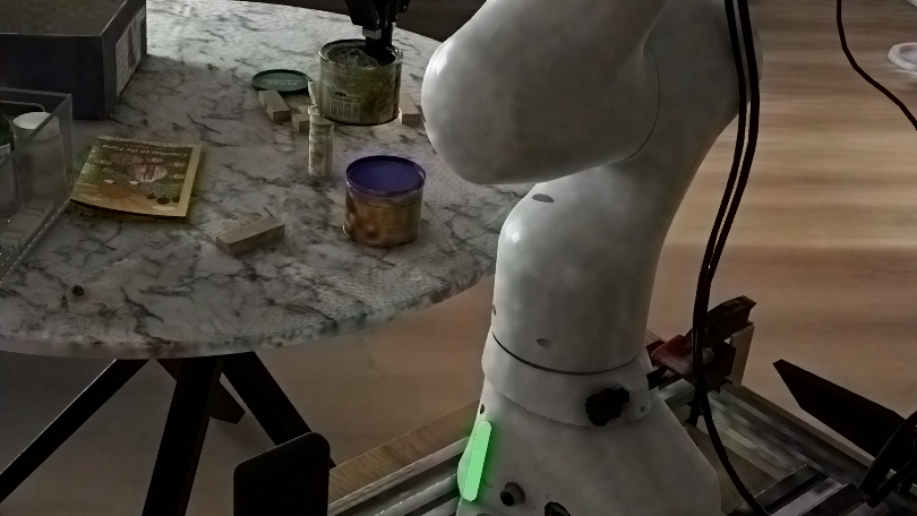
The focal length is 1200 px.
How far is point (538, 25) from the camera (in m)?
0.705
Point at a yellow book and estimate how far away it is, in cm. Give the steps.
Location: (154, 169)
Opposite edges: (80, 172), (194, 184)
Size in pixels = sqrt((194 - 80)**2 + (184 - 172)**2) = 115 px
Actual size ~ 13.2 cm
Distance from the camera = focal length * actual size / size in pixels = 1200 * 13.2 / 115 = 137.7 cm
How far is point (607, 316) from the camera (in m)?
0.811
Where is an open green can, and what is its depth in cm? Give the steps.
Location: (358, 84)
Opposite edges: (319, 80), (400, 84)
Size in pixels = sqrt((400 - 319)**2 + (84 - 80)**2) = 81 px
Actual size ~ 8.2 cm
Distance from the camera = focal length * actual size / size in pixels = 1200 * 8.2 / 81 = 121.5 cm
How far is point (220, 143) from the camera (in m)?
1.528
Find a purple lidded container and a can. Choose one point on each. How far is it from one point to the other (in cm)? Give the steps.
Purple lidded container: at (369, 173), depth ~ 131.0 cm
Can: at (400, 224), depth ~ 128.8 cm
Difference in the image plane ~ 6.4 cm
Depth difference = 131.0 - 128.8 = 2.2 cm
Total distance = sqrt(difference in the image plane**2 + depth difference**2) = sqrt(6.4**2 + 2.2**2) = 6.8 cm
